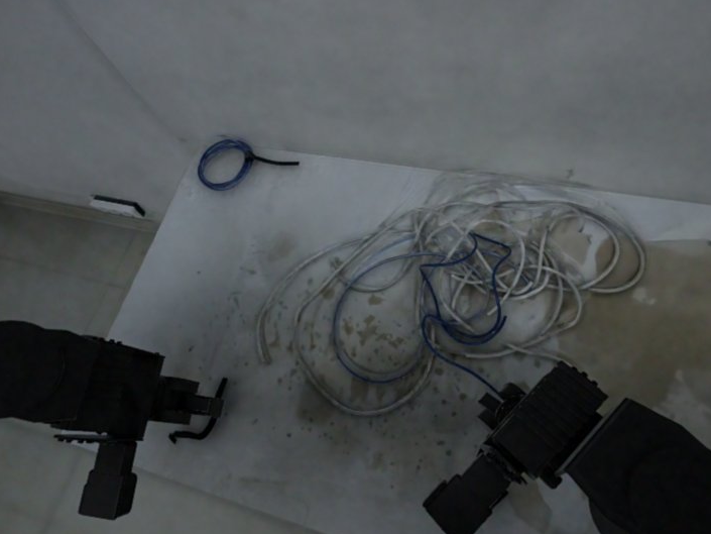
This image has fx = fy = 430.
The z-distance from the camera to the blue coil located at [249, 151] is 85 centimetres.
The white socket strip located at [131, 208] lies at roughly 150 centimetres from the camera.
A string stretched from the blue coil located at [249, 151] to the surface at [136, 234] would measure 115 centimetres.
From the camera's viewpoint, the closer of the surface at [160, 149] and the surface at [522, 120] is the surface at [522, 120].
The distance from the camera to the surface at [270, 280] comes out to 76 centimetres.
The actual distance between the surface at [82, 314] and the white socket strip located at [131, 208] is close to 50 centimetres.
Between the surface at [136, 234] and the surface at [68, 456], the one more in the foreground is the surface at [68, 456].
